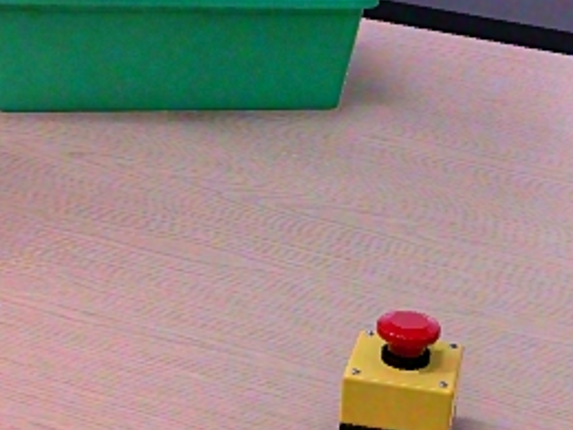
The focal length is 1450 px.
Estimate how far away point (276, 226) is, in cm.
123.1
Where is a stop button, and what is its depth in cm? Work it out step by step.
Position in the image: (395, 384)
Opposite edges: (341, 379), (458, 396)
Size in pixels = √((458 − 341)² + (396 − 379)²) = 118 px
Actual size ≈ 7.1 cm
Distance = focal length × actual size ÷ size in pixels = 1450 × 7.1 ÷ 118 = 87.2 cm
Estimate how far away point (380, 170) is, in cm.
137.3
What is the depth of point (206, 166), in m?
1.344
